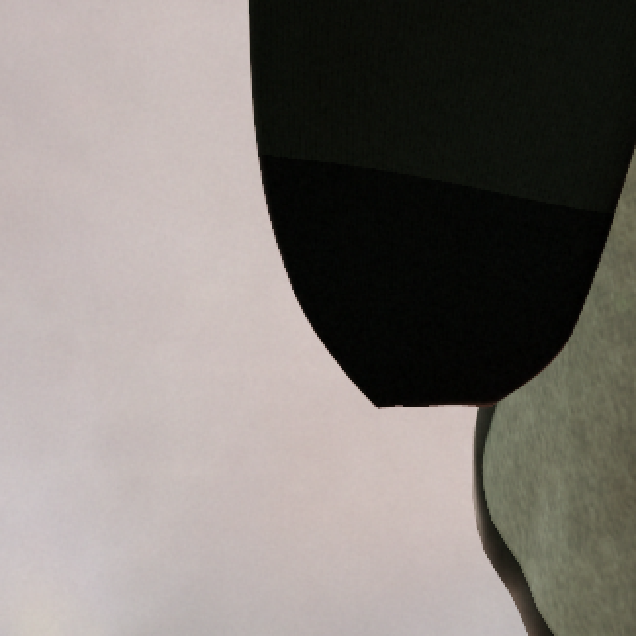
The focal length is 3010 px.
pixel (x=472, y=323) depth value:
50.9 centimetres.
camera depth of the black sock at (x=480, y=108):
49.8 centimetres.
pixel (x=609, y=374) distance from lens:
58.3 centimetres.
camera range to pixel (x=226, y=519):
103.4 centimetres.
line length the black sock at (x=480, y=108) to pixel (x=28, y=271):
53.3 centimetres.
